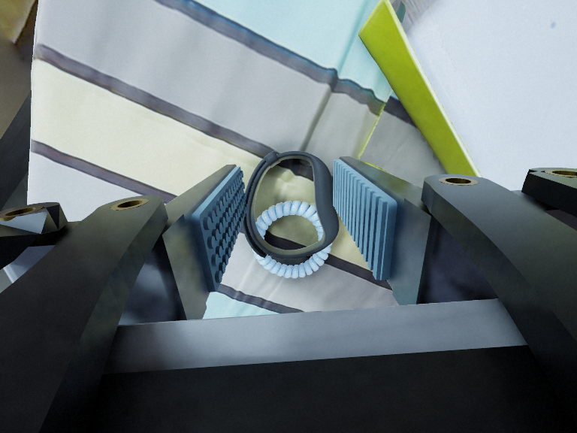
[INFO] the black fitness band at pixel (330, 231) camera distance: 13.8 centimeters.
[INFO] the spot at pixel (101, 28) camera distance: 12.8 centimeters.
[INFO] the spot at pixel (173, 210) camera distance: 5.6 centimeters.
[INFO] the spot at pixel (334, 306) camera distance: 19.3 centimeters.
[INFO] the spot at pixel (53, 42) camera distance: 13.0 centimeters.
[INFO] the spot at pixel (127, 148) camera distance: 15.0 centimeters.
